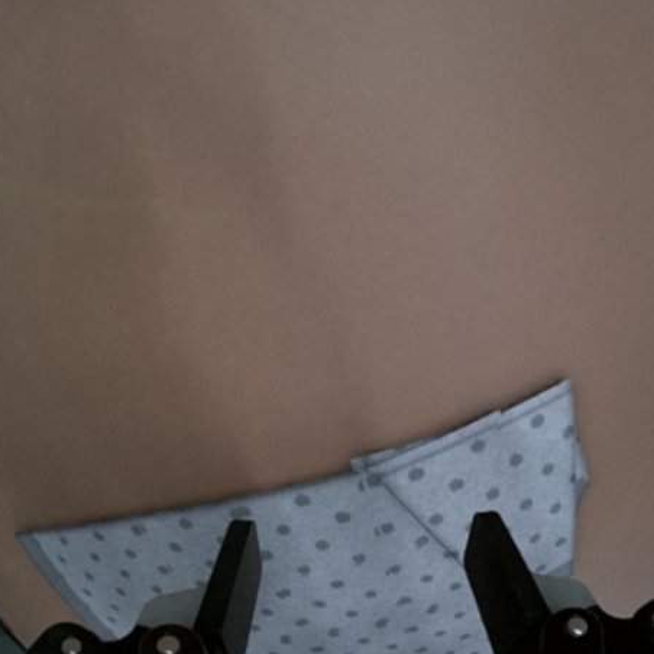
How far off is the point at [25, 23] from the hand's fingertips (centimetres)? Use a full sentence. The gap from the gripper tips to the point at [25, 23] is around 35.4 cm.
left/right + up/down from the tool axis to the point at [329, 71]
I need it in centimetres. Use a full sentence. Along its own axes, the gripper should go toward the point at [329, 71] by 1.2 cm left and 16.5 cm up.
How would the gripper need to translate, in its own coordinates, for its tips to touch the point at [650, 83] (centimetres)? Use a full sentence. The three-part move needed to put the fingertips on the point at [650, 83] is 20.1 cm right, 19.8 cm up and 11.3 cm forward.
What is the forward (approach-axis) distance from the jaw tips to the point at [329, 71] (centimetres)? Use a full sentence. To be level with the point at [329, 71], the gripper must still advance 10.8 cm.
